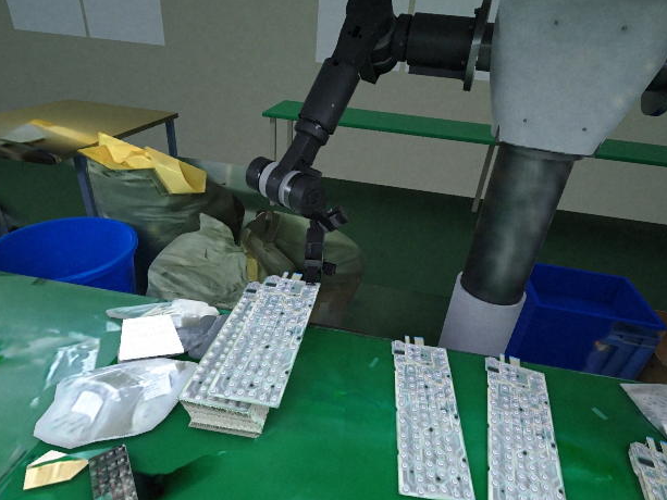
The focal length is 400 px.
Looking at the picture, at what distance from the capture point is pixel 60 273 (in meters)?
1.700

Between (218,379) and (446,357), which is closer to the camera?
(218,379)

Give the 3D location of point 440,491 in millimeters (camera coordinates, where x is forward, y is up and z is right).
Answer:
(636, -387, 171)

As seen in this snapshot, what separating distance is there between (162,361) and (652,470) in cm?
91.7

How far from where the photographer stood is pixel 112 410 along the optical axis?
2.289ft

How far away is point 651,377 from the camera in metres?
1.678

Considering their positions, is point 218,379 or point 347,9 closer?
point 218,379

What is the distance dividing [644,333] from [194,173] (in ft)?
6.342

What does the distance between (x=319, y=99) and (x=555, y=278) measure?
166.5 centimetres

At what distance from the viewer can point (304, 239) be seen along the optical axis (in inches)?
71.04

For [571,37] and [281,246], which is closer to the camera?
[571,37]

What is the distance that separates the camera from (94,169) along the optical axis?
165.4cm

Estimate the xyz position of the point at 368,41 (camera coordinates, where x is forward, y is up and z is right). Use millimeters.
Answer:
(793, 415, 70)

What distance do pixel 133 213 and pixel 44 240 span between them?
0.346m

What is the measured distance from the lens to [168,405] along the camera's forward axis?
0.726 metres

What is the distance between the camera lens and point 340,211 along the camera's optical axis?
1117mm

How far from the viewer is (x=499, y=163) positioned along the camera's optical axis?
34.65 inches
